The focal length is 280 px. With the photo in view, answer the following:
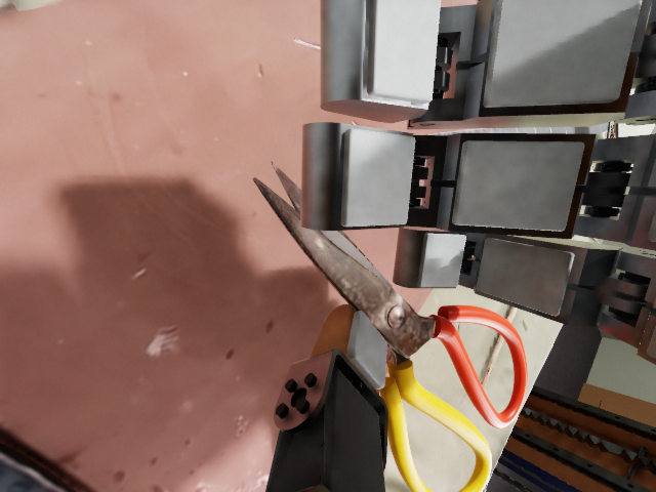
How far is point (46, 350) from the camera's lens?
0.404 feet

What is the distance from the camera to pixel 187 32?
0.511 ft

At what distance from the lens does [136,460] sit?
0.140m

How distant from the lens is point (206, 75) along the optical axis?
162 millimetres

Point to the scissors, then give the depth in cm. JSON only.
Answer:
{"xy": [378, 295], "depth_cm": 13.1}

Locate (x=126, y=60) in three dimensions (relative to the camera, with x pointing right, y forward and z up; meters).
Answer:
(-0.103, 0.143, 0.094)

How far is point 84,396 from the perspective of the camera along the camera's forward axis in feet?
0.425

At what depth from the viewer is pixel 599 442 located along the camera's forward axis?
43.3 centimetres

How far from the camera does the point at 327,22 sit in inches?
2.68

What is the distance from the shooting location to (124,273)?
0.454 feet

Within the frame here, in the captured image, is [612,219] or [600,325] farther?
[600,325]

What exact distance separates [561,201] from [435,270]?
2.30 inches

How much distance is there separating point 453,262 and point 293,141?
0.418ft

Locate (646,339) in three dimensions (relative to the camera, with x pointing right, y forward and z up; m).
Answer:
(0.102, 0.090, -0.030)

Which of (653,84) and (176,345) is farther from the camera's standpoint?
(176,345)

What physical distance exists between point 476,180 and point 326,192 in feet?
0.158

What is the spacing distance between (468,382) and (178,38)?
9.91 inches

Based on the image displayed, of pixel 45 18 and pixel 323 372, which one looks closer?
pixel 323 372
